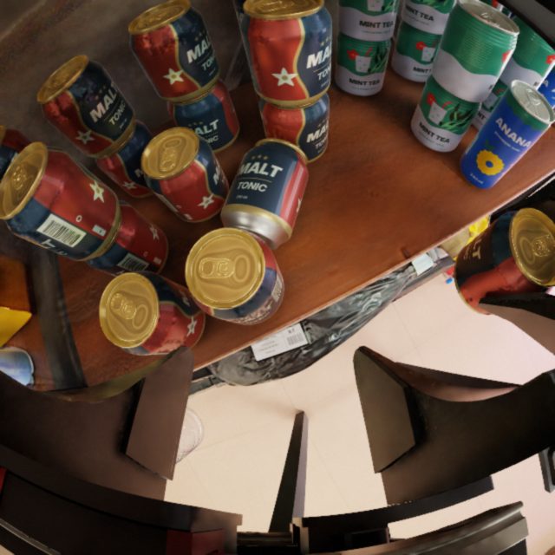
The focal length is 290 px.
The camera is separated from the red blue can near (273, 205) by 221 mm.
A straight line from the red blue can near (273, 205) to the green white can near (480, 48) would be 227 mm long.
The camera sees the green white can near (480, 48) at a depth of 136 mm.
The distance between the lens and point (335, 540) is 67 mm.
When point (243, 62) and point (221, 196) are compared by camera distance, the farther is point (243, 62).
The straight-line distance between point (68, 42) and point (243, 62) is 226 mm.
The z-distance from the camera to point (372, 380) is 112 mm.
